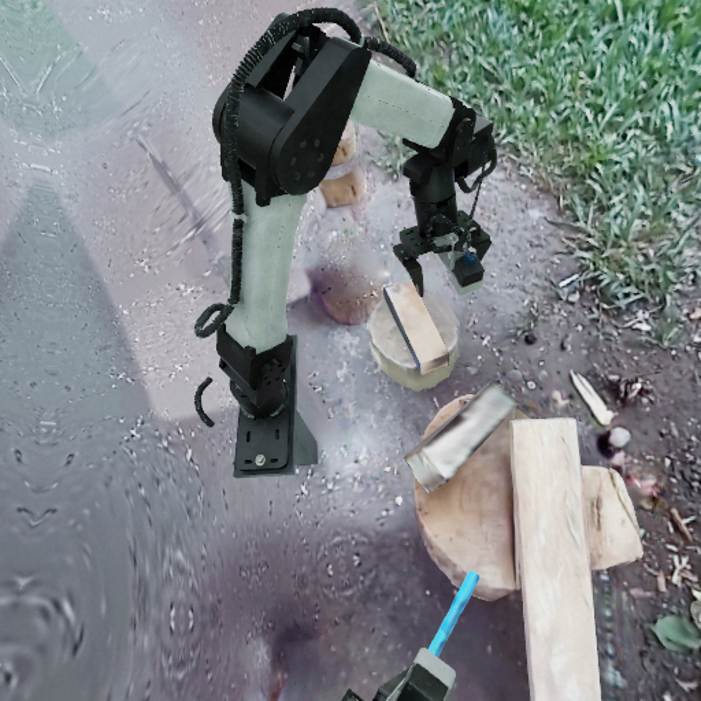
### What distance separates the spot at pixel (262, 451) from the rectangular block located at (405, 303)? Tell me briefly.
Somewhere around 39.6 centimeters.

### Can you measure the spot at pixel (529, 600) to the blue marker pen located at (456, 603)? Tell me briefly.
Somewhere around 9.1 centimeters.

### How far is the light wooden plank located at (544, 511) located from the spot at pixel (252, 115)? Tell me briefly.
Around 49.5 centimeters.

